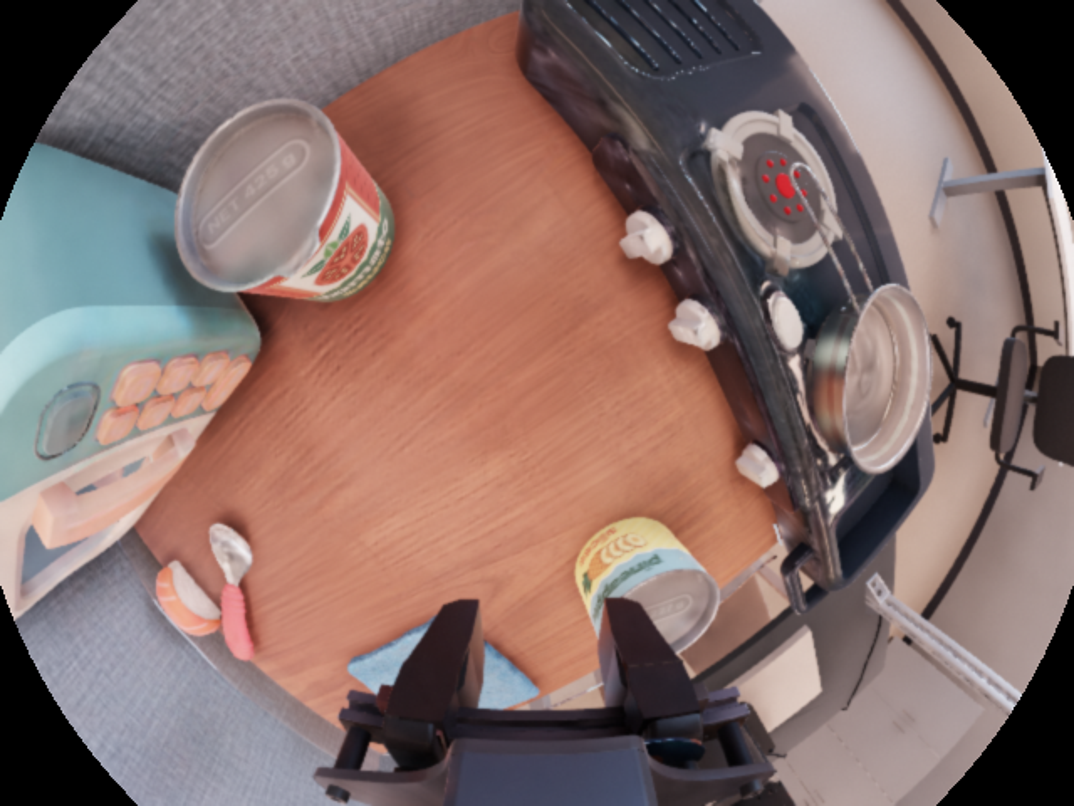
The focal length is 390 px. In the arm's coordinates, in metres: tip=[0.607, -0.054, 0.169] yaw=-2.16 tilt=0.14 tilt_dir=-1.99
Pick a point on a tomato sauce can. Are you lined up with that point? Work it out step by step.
Tomato sauce can: at (356, 225)
Spot straight below the gripper: (515, 502)
Offset right in the image: about -0.059 m
Offset up in the image: about 0.128 m
Image right, in the arm's axes = (cos(yaw), sin(yaw)) = (cos(-2.16), sin(-2.16)) = (-0.556, -0.831)
Image up, in the arm's axes = (-sin(yaw), cos(yaw)) = (0.831, -0.556)
Move = offset right * image right + offset up * image up = -0.059 * (-0.556, -0.831) + 0.128 * (0.831, -0.556) = (0.139, -0.022) m
New position = tip + move = (0.607, -0.054) + (0.139, -0.022) = (0.746, -0.076) m
Distance to move = sqrt(0.139^2 + (-0.022)^2) = 0.141 m
Lined up (within 0.02 m)? 0.141 >= 0.02, so no
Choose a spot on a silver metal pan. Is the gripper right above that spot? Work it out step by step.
Silver metal pan: at (876, 383)
Spot straight below the gripper: (515, 502)
Offset right in the image: about 0.203 m
Offset up in the image: about 0.070 m
Image right, in the arm's axes = (cos(yaw), sin(yaw)) = (cos(-2.16), sin(-2.16)) = (-0.556, -0.831)
Image up, in the arm's axes = (-sin(yaw), cos(yaw)) = (0.831, -0.556)
Move = offset right * image right + offset up * image up = 0.203 * (-0.556, -0.831) + 0.070 * (0.831, -0.556) = (-0.055, -0.208) m
New position = tip + move = (0.607, -0.054) + (-0.055, -0.208) = (0.552, -0.262) m
Distance to move = sqrt((-0.055)^2 + (-0.208)^2) = 0.215 m
Lined up (within 0.02 m)? 0.215 >= 0.02, so no
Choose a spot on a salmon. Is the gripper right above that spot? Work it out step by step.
Salmon: at (188, 617)
Spot straight below the gripper: (515, 502)
Offset right in the image: about -0.231 m
Offset up in the image: about -0.083 m
Image right, in the arm's axes = (cos(yaw), sin(yaw)) = (cos(-2.16), sin(-2.16)) = (-0.556, -0.831)
Image up, in the arm's axes = (-sin(yaw), cos(yaw)) = (0.831, -0.556)
Move = offset right * image right + offset up * image up = -0.231 * (-0.556, -0.831) + (-0.083) * (0.831, -0.556) = (0.059, 0.238) m
New position = tip + move = (0.607, -0.054) + (0.059, 0.238) = (0.666, 0.184) m
Distance to move = sqrt(0.059^2 + 0.238^2) = 0.245 m
Lined up (within 0.02 m)? 0.245 >= 0.02, so no
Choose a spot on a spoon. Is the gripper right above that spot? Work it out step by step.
Spoon: at (234, 623)
Spot straight below the gripper: (515, 502)
Offset right in the image: about -0.197 m
Offset up in the image: about -0.089 m
Image right, in the arm's axes = (cos(yaw), sin(yaw)) = (cos(-2.16), sin(-2.16)) = (-0.556, -0.831)
Image up, in the arm's axes = (-sin(yaw), cos(yaw)) = (0.831, -0.556)
Move = offset right * image right + offset up * image up = -0.197 * (-0.556, -0.831) + (-0.089) * (0.831, -0.556) = (0.036, 0.213) m
New position = tip + move = (0.607, -0.054) + (0.036, 0.213) = (0.643, 0.159) m
Distance to move = sqrt(0.036^2 + 0.213^2) = 0.216 m
Lined up (within 0.02 m)? 0.216 >= 0.02, so no
